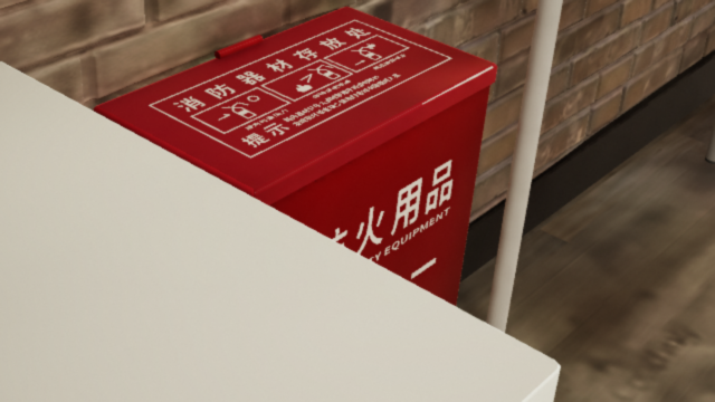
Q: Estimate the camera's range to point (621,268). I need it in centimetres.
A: 177.7
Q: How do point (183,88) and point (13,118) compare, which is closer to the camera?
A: point (13,118)
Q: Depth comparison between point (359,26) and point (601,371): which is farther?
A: point (601,371)
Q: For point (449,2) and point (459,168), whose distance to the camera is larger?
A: point (449,2)
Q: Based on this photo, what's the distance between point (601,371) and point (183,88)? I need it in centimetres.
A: 81.4
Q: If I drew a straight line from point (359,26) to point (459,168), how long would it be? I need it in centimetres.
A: 18.6
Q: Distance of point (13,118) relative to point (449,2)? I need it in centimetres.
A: 96.9
